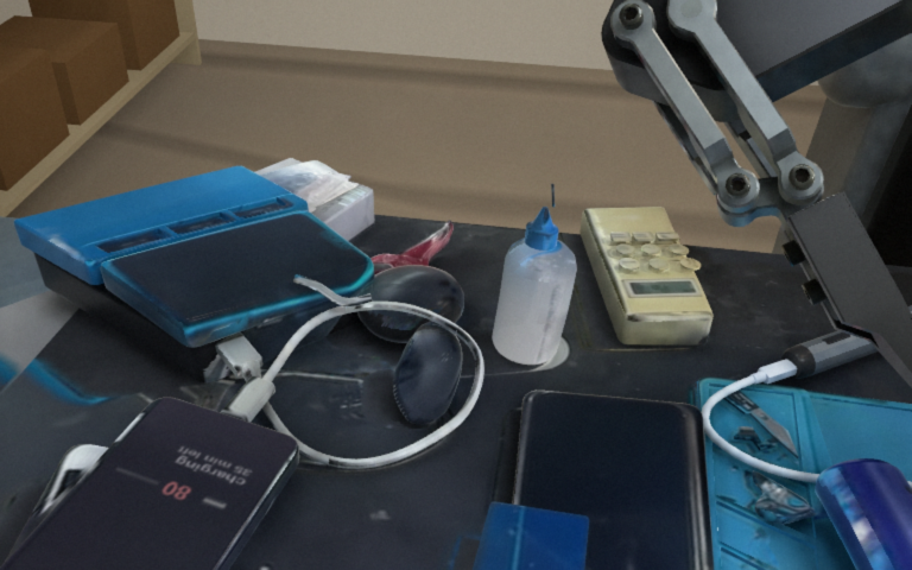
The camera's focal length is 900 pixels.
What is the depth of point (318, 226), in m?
0.50
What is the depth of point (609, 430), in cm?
41.5
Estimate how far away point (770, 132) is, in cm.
19.3
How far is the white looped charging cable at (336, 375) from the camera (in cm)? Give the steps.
True size ≈ 12.8 cm
Edges: (216, 344), (470, 411)
Size in the image = √((470 − 216)² + (411 − 344)²) = 263 px
Distance = focal length × true size / size in the image = 900 × 12.8 / 263 = 43.8 cm
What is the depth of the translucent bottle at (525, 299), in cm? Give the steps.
True size ≈ 3.5 cm
Edges: (500, 295), (568, 306)
Size in the image = √((568 − 500)² + (306 − 295)²) = 69 px
Distance = focal length × true size / size in the image = 900 × 3.5 / 69 = 45.7 cm
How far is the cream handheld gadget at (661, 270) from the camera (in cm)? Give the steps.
True size ≈ 5.6 cm
Edges: (601, 292), (694, 259)
Size in the image = √((694 − 601)² + (292 − 259)²) = 99 px
Distance = focal length × true size / size in the image = 900 × 5.6 / 99 = 50.9 cm
